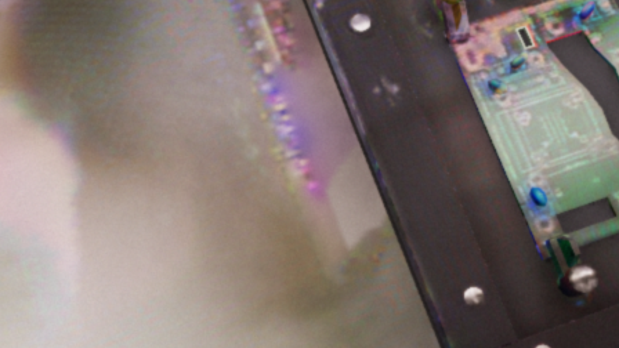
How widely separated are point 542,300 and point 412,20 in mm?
103

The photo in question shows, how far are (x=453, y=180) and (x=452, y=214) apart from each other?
0.01 meters

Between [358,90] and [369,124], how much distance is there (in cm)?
1.2

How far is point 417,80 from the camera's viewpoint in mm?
316

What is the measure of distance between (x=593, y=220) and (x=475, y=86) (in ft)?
0.19

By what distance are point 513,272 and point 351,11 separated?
3.95 inches

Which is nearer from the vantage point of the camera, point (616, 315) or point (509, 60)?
point (616, 315)

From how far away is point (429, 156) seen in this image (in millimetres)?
301

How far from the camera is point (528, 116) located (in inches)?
12.34

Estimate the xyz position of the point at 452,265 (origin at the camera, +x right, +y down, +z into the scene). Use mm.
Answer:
(44, 29, 292)

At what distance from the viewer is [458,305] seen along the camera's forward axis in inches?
11.37

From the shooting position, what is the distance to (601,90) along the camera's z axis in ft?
1.05

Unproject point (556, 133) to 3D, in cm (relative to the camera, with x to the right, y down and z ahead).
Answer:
(8.1, -1.3, 31.3)

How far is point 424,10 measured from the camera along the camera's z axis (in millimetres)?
323

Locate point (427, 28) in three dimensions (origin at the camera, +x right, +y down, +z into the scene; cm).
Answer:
(4.0, -5.0, 32.1)

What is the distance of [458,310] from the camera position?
0.946ft

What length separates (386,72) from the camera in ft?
1.01

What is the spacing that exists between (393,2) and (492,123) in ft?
0.18

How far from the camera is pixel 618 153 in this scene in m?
0.31
